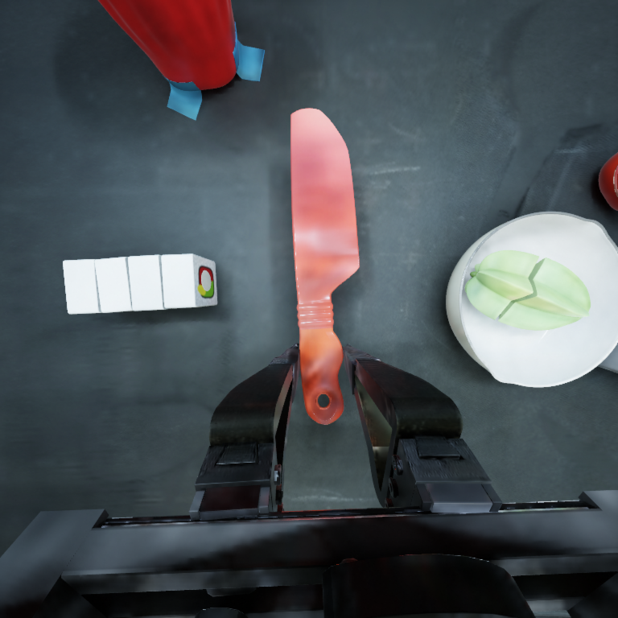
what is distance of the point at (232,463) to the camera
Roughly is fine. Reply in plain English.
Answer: About 6 cm.
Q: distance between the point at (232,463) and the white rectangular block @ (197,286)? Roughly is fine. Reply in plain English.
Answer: Around 12 cm.
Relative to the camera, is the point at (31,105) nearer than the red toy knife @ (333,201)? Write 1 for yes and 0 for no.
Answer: 0
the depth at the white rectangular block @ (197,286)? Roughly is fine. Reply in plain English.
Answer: Depth: 15 cm.
